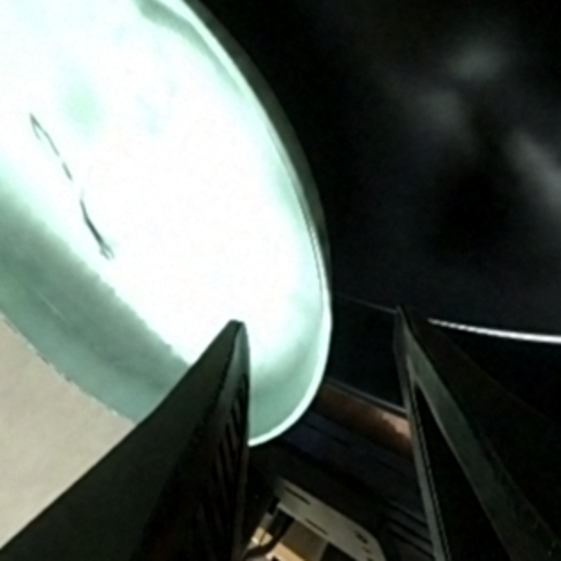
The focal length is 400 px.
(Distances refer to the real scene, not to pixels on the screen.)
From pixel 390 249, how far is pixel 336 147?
3.3 centimetres

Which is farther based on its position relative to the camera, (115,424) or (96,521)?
(115,424)

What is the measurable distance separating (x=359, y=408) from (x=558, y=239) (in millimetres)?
146

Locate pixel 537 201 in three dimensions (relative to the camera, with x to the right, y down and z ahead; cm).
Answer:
(5.2, -1.7, 7.6)

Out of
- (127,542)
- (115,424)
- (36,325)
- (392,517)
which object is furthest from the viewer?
(115,424)

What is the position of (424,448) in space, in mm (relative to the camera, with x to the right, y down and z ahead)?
(28, 30, 86)

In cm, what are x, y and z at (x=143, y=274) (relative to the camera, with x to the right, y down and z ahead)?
(-5.1, -0.6, 16.0)

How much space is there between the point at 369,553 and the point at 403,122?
0.713 feet

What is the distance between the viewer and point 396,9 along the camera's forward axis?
63 mm

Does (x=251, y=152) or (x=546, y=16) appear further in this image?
(x=251, y=152)

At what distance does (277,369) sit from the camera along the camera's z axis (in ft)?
0.490

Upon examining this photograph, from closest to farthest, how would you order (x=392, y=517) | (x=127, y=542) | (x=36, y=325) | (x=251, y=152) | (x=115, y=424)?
(x=127, y=542)
(x=251, y=152)
(x=36, y=325)
(x=392, y=517)
(x=115, y=424)

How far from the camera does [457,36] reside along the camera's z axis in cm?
6.1

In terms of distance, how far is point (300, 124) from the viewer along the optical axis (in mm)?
95

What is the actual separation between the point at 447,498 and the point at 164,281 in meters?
0.111

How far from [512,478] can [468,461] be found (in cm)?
1.1

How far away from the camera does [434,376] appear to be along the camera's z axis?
6.9cm

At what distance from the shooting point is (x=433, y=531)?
0.084m

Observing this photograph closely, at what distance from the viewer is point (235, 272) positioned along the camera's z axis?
0.134 m

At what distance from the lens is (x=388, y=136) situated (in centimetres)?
8.4

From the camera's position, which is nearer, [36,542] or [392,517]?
[36,542]

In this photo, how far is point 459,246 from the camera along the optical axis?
0.315ft

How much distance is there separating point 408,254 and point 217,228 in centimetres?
5.8
